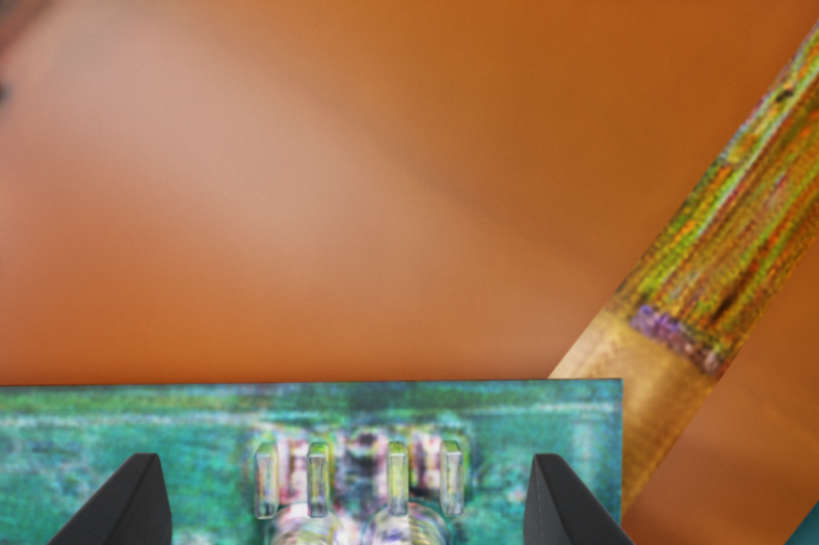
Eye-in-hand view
<question>Does aligning the hand with pixel <678, 39> involve moving right?
1: No 2: Yes</question>
<answer>2</answer>
<question>Is pixel <349, 75> within a radius of 0.03 m around the gripper fingertips?
1: No 2: Yes</question>
<answer>1</answer>
<question>Would the hand remain short of pixel <678, 39> following a 0.02 m forward move along its axis?
1: No 2: Yes</question>
<answer>2</answer>
